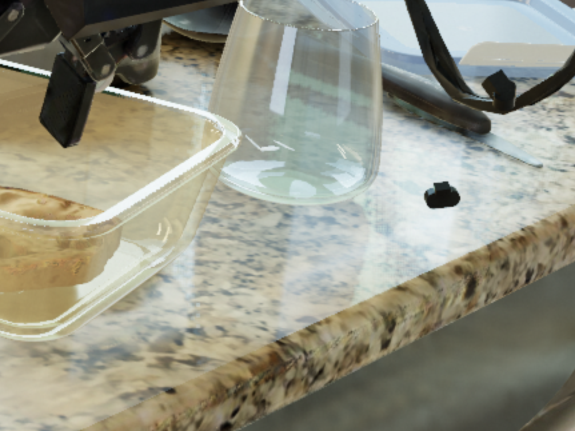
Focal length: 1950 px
In three-dimensional space, how far apart are point 119,355 and point 410,200 (centimeters)? Answer in JSON.
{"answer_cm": 24.0}
How far does point 119,355 lie from the point of view of this shot (centimeters)? Answer in JSON.
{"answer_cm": 75.5}
the depth at point 280,268 (centimeters)? Answer in JSON.
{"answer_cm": 85.3}
Kindly provide the distance between point 386,332 and point 386,374. I need it in centimeters. Answer in JSON.
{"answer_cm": 7.4}
Point 335,284 is how far from point 280,268 (centimeters)? Answer in JSON.
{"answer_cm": 2.6}
How far is point 386,374 from me, looking through this camera (centimeters)? Answer in JSON.
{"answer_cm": 90.6}
Give the depth of point 410,200 relative to the camera. I need it in centimeters. Answer in JSON.
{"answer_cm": 95.1}
